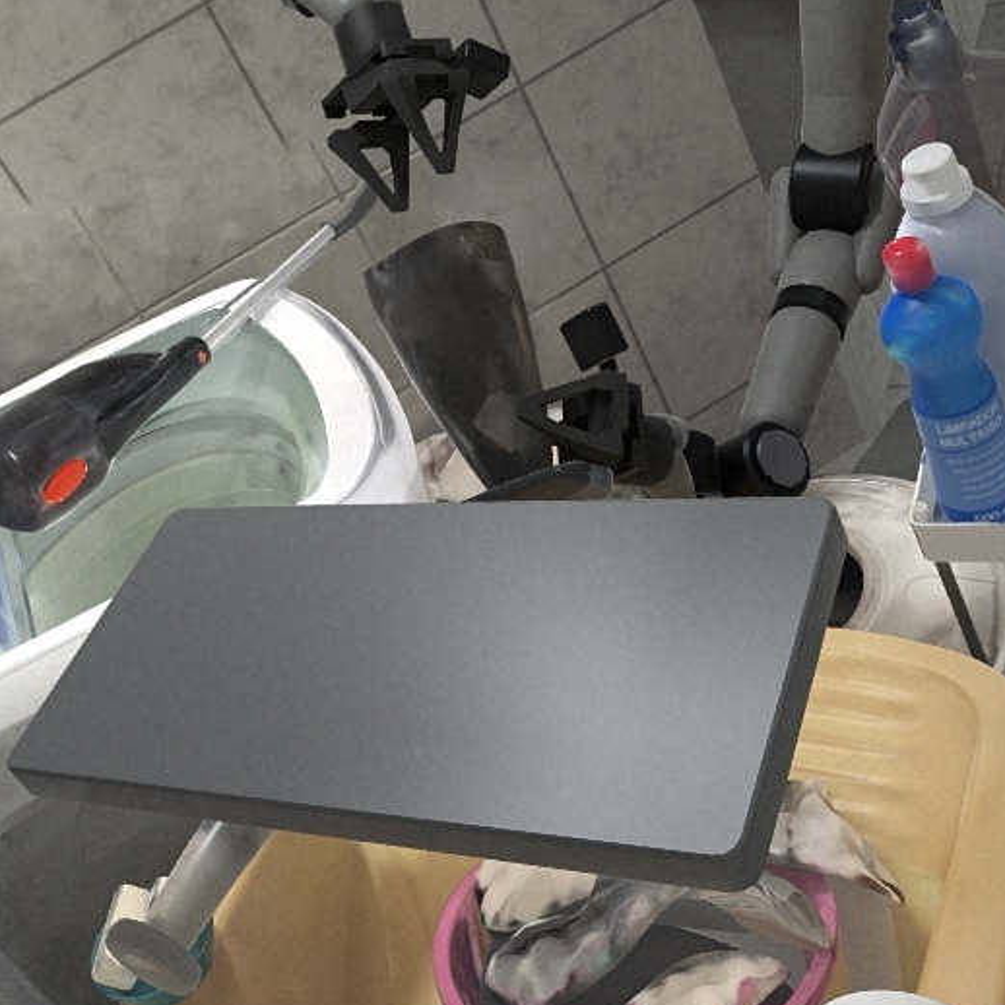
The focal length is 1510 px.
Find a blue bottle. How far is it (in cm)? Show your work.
Pixel: (912, 323)
Opposite edges: (914, 415), (1000, 393)
Span in pixels = √((1000 - 914)² + (415 - 393)²) = 89 px
Actual span ≈ 5.8 cm
Depth = focal length × actual span / span in pixels = 1510 × 5.8 / 89 = 98.4 cm
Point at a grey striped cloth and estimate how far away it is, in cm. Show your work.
Pixel: (559, 959)
Opposite edges: (489, 962), (804, 892)
Span in pixels = √((804 - 489)² + (962 - 892)²) = 323 px
Actual span ≈ 20.2 cm
Depth = focal length × actual span / span in pixels = 1510 × 20.2 / 323 = 94.4 cm
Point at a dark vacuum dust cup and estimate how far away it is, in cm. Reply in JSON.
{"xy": [456, 297], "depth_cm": 105.4}
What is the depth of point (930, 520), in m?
1.081
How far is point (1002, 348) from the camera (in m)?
1.047
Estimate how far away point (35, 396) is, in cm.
146.6
